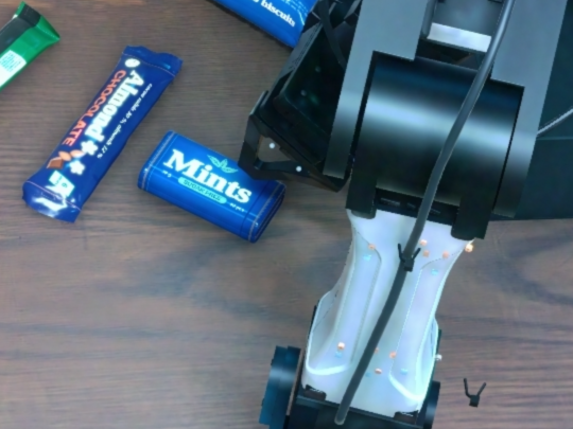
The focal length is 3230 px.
Operator: Nearer to camera: pixel <431, 144>, or the dark blue chocolate bar at <133, 82>?
Robot: Pixel <431, 144>
Operator: Could you estimate how far the blue rectangular container at <179, 157> is from the camera? (Unit: m)
Robot: 1.93 meters
Operator: camera to pixel <560, 227> distance pls
(Unit: m)
Robot: 1.97 meters
Operator: At what distance from the camera does pixel <423, 421> appear? (Unit: m)
Robot: 1.66 meters
Operator: Depth reading at pixel <349, 48>? (Unit: m)
Robot: 1.79 meters
Operator: Please tell me the depth of pixel <50, 77> as seen from the camera. (Unit: m)
Robot: 1.99 meters
Operator: depth from camera for pixel <13, 117>
(Unit: m)
Robot: 1.96 meters
